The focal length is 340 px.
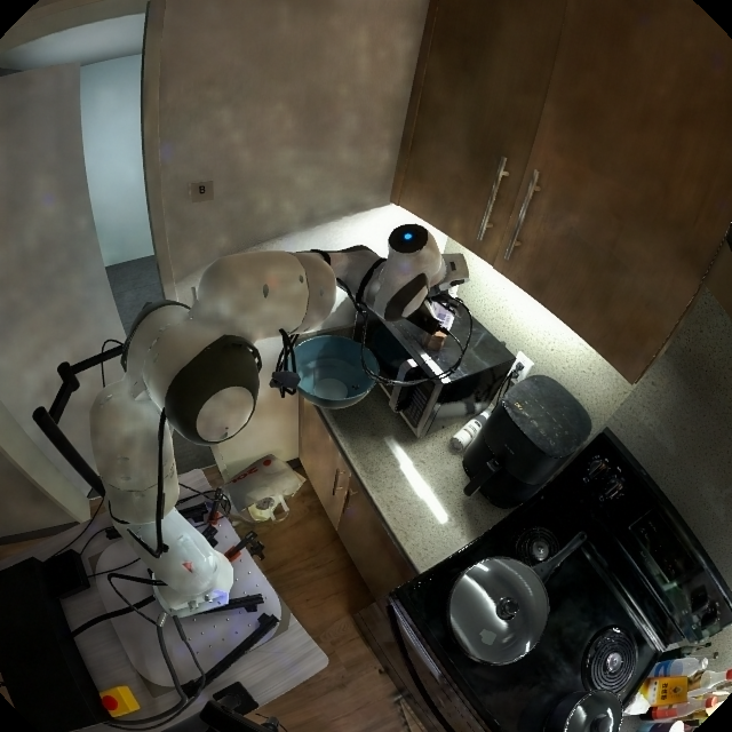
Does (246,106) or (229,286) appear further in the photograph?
(246,106)

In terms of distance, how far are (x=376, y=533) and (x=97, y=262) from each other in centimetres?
170.7

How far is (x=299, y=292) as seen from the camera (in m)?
0.377

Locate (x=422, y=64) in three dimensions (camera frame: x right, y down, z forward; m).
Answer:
(0.156, -0.828, 0.660)

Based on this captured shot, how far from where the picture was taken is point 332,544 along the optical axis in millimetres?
1548

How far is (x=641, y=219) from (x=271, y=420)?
1456mm

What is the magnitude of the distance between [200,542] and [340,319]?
37.15 inches

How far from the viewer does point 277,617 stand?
65.9 centimetres

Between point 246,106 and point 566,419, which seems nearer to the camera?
point 246,106

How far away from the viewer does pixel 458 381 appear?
895 mm

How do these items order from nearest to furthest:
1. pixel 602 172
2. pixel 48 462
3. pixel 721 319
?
pixel 602 172 → pixel 721 319 → pixel 48 462

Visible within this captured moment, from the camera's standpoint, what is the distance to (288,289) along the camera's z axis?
1.199ft

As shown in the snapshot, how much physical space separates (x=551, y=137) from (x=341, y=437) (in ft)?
3.157

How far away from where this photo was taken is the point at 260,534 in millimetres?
1519

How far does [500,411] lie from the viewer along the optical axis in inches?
33.18

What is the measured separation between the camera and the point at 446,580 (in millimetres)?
697

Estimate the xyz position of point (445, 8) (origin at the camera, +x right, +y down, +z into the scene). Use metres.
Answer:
(0.206, -0.925, 0.504)
